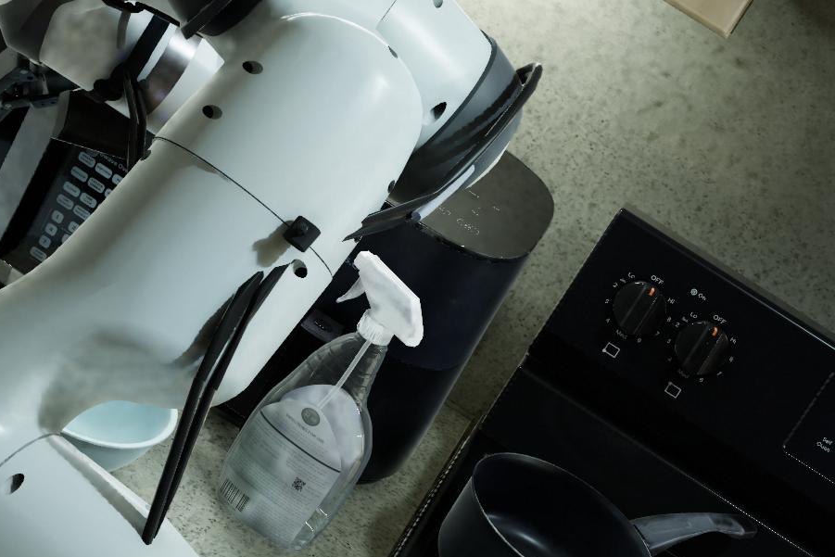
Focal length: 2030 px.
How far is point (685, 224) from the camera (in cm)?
210.5
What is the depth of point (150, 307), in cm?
92.7
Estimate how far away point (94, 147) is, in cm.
153.1
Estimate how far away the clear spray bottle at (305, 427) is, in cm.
184.8
